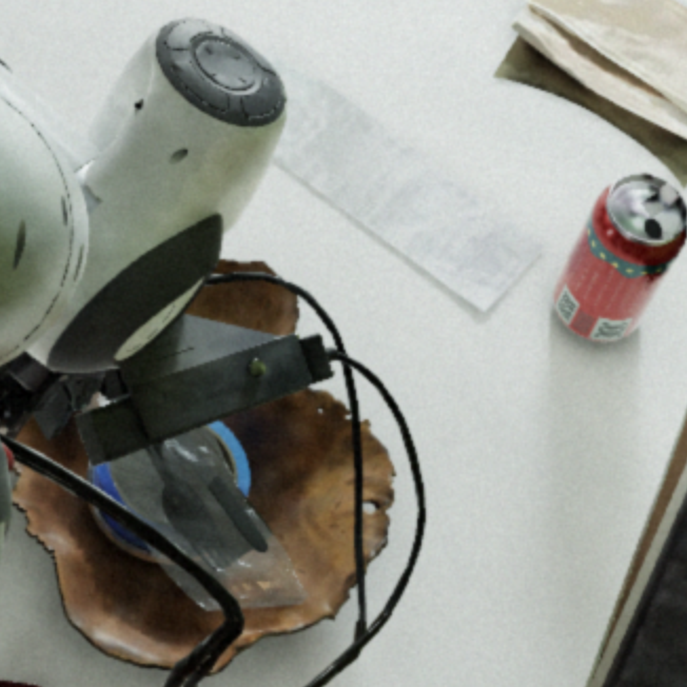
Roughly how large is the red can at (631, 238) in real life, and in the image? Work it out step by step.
Real size ≈ 12.5 cm
Opposite edges: (582, 336), (661, 179)
Size in the image = √((661 - 582)² + (336 - 179)²) = 176 px
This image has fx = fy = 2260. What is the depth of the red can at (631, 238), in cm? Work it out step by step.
Depth = focal length × real size / size in the image = 2260 × 12.5 / 176 = 160.5 cm
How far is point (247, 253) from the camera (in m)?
1.550
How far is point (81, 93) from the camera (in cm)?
158.1
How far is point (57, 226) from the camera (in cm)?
79.7
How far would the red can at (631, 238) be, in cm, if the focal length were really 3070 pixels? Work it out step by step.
Depth = focal length × real size / size in the image = 3070 × 12.5 / 176 = 218.0 cm
